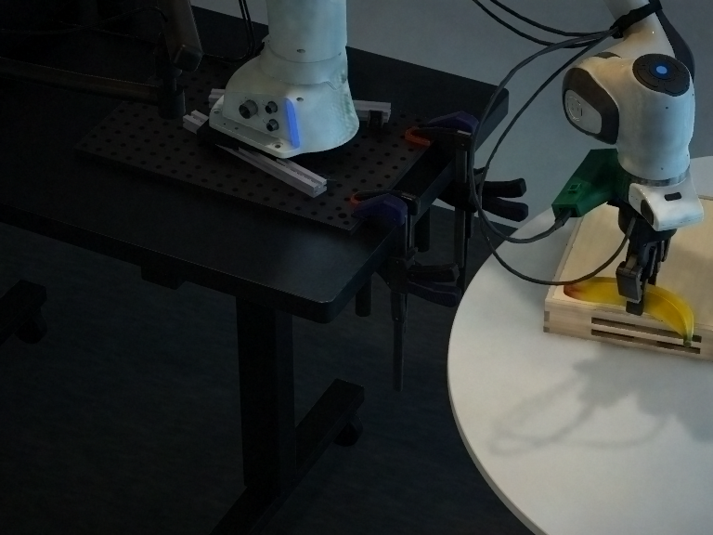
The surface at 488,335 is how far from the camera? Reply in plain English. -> Its depth is about 2.90 meters.
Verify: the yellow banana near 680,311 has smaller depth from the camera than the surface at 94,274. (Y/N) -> Y
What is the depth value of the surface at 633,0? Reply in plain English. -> 2.66 meters.
